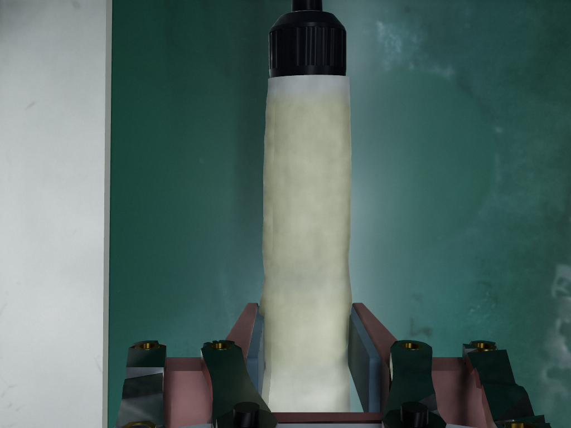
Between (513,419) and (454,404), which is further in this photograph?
(454,404)

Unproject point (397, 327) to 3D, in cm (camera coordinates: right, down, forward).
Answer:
(9.0, 9.1, 41.6)

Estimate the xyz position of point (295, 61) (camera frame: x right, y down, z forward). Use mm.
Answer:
(3, -48, 164)

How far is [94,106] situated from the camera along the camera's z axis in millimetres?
1127

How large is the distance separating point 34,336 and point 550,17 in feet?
4.011

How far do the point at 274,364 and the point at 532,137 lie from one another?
0.989 feet

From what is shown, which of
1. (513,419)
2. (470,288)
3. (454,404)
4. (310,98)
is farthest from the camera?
(470,288)

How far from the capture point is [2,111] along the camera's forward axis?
3.708 feet

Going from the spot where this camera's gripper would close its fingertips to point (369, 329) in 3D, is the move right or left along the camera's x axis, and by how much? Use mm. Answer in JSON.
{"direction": "right", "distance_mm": 19}

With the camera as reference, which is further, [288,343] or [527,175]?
[527,175]

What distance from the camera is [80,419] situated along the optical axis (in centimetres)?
125.3

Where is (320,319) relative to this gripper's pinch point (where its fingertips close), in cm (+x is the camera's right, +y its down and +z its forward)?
(0.4, -0.9, -2.4)

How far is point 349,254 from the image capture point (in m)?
0.406

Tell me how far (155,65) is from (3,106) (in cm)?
91.4

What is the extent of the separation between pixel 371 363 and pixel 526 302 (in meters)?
0.319

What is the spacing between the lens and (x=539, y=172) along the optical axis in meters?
0.394

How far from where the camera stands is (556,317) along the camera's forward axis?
0.413 metres

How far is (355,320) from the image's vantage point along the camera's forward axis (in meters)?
0.178

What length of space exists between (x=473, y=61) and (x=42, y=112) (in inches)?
39.65

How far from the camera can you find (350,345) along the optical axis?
18.2cm

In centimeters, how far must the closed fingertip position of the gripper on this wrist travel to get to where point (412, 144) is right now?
23.3

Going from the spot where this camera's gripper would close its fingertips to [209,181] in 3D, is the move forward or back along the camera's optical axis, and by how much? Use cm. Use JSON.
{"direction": "forward", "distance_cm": 19.9}

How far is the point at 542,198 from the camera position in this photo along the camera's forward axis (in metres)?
0.397

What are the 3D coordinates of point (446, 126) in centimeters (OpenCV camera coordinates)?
(12.0, -6.5, 38.9)

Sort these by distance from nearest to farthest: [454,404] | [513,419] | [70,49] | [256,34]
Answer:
[513,419] → [454,404] → [256,34] → [70,49]

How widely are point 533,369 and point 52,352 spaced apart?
3.660 feet
